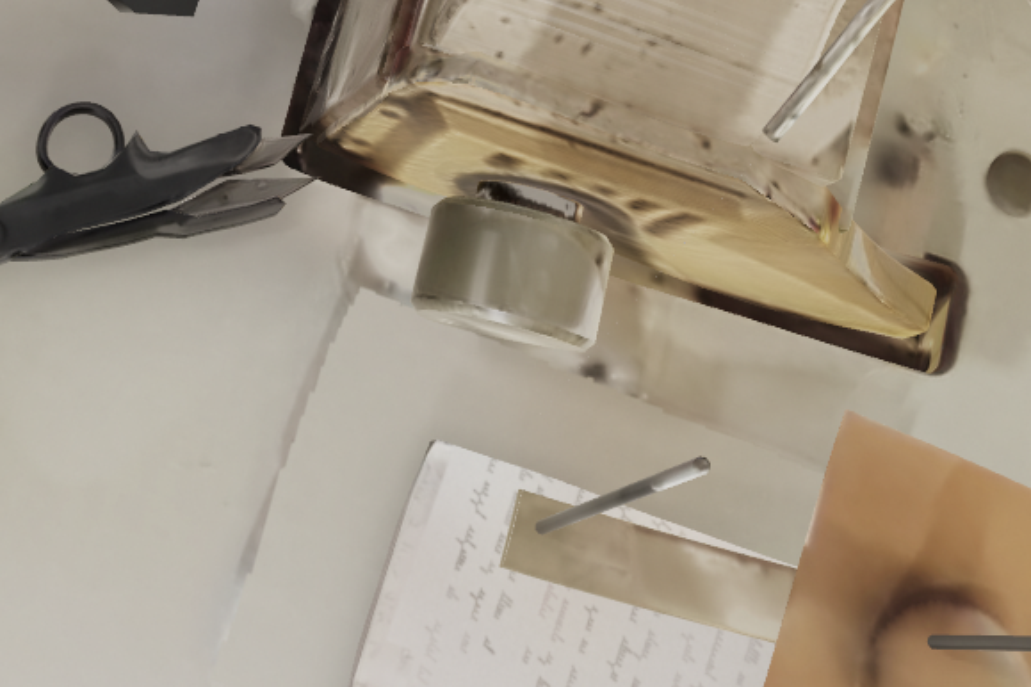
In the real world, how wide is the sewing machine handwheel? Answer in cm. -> 6.3
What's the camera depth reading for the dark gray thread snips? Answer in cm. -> 82.0
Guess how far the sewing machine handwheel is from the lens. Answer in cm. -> 77.6
